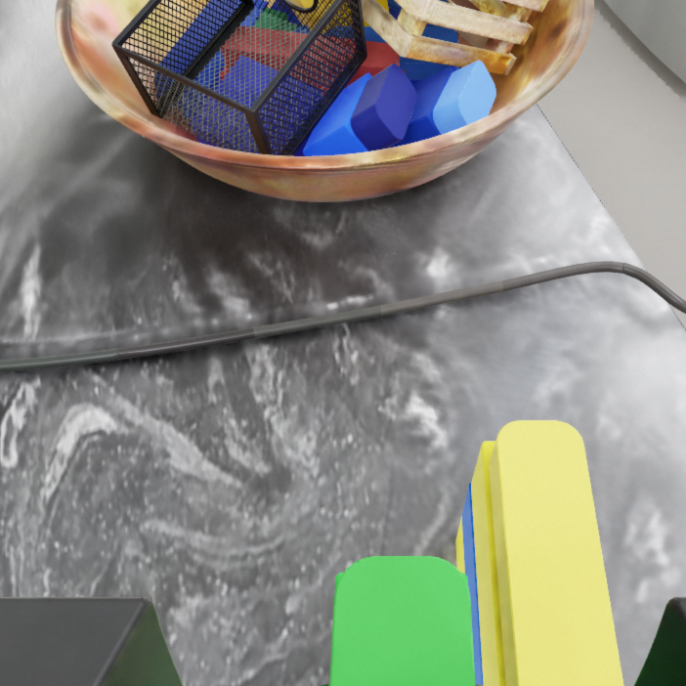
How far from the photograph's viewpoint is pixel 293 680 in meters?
0.292

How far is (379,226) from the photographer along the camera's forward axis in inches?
17.46

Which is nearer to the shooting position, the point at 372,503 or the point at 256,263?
the point at 372,503

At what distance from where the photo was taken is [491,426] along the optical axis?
354 millimetres

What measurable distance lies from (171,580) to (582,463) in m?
0.215

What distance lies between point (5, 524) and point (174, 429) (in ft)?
0.305

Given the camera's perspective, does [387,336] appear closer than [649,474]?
No

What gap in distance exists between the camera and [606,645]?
16.9cm

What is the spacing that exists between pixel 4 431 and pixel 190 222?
174mm

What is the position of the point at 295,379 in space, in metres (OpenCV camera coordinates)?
(-0.027, 0.021, 0.380)

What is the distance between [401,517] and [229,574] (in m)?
0.088

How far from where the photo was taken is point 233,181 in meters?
0.412

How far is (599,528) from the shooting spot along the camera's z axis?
31.8 centimetres

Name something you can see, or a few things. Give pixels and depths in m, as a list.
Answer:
- dark cable (371, 312): 0.396 m

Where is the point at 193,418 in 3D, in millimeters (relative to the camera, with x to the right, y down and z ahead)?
(-82, 42, 371)

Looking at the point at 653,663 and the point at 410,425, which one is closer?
the point at 653,663

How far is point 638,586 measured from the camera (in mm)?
300

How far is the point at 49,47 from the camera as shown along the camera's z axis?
1.912 ft
